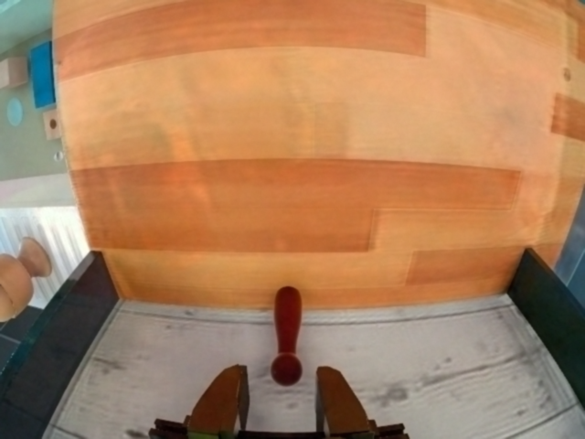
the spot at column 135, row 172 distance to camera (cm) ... 16
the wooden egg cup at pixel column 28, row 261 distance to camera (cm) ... 17
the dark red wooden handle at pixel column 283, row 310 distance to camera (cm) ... 17
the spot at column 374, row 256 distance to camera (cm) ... 18
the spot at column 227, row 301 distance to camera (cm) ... 20
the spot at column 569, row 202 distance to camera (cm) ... 16
